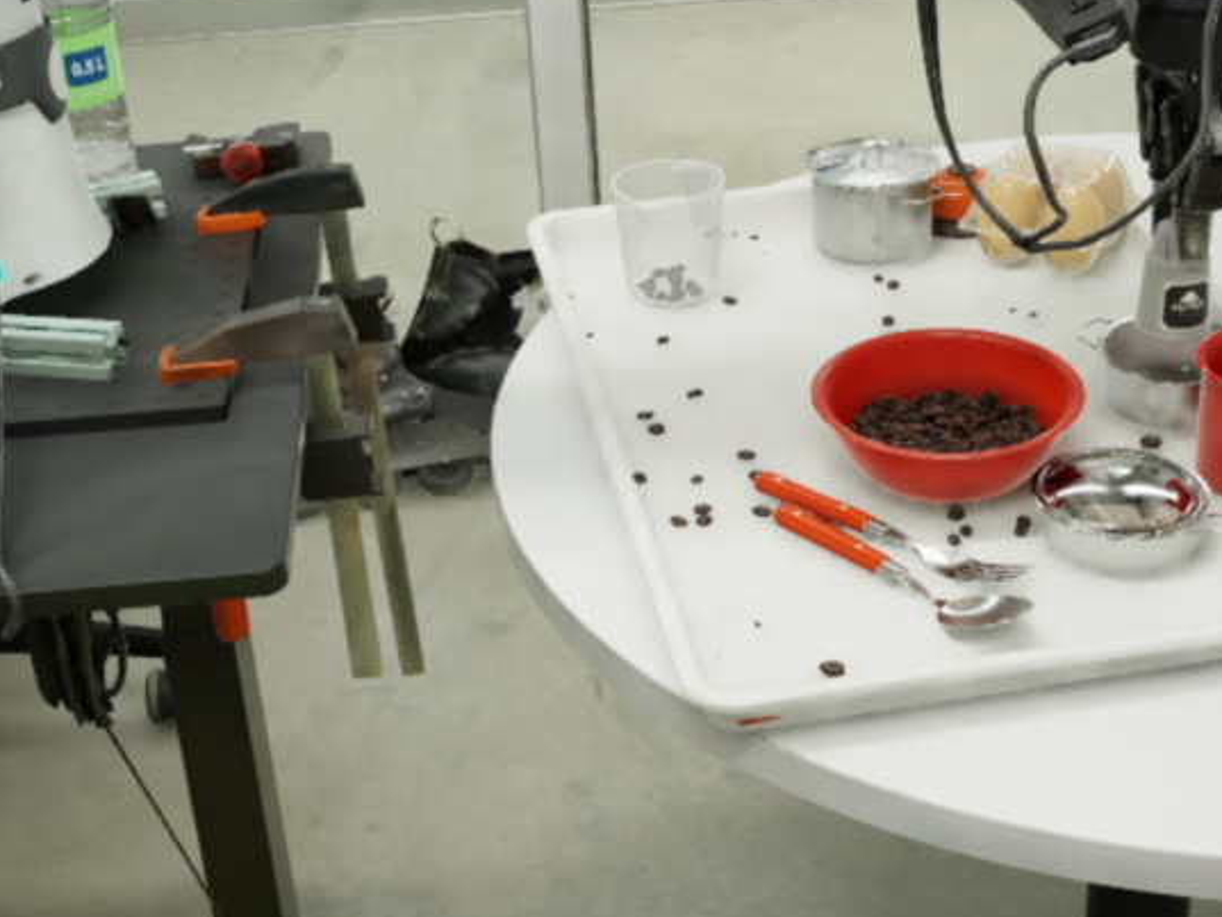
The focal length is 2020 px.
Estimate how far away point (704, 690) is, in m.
1.03
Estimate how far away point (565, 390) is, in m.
1.40
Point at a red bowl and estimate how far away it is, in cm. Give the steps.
Location: (902, 358)
Edge pixels: (819, 415), (1078, 415)
Span in pixels = 1078 - 819 = 259 px
True span ≈ 15.1 cm
Distance from the camera = focal length * true span / span in pixels = 2020 * 15.1 / 259 = 117.8 cm
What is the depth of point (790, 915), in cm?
194.6
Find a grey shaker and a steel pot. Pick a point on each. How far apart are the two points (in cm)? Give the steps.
Grey shaker: at (1168, 308), depth ≈ 125.4 cm
Steel pot: at (906, 212), depth ≈ 149.3 cm
Gap in the image plane ≈ 14.5 cm
Depth gap = 149.3 - 125.4 = 23.9 cm
Distance = sqrt(gap in the image plane^2 + depth gap^2) = sqrt(14.5^2 + 23.9^2) = 28.0 cm
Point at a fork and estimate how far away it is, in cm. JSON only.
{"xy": [872, 526], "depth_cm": 119.0}
